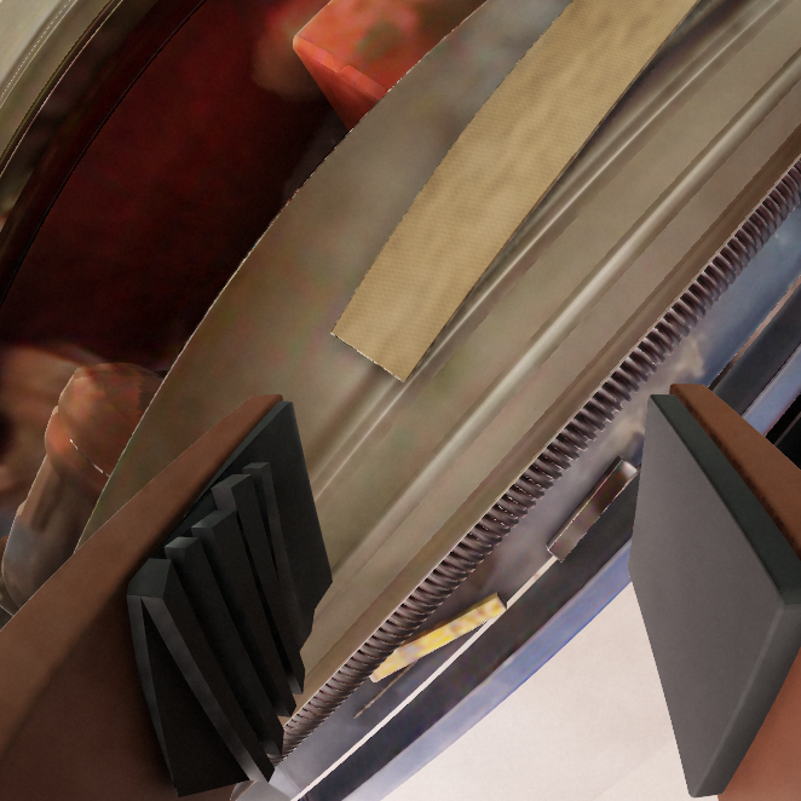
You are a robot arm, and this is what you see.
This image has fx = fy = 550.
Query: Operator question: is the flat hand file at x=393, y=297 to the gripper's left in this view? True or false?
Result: True.
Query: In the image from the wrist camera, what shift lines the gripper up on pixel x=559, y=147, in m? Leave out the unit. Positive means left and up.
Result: -0.02, +0.05
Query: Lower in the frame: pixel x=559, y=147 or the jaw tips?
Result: The jaw tips.
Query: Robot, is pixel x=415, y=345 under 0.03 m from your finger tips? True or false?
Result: False.
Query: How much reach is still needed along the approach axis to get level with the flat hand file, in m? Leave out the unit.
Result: 0.06
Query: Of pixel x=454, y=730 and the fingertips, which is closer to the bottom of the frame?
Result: Pixel x=454, y=730.
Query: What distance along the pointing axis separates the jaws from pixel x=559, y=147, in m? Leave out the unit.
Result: 0.07
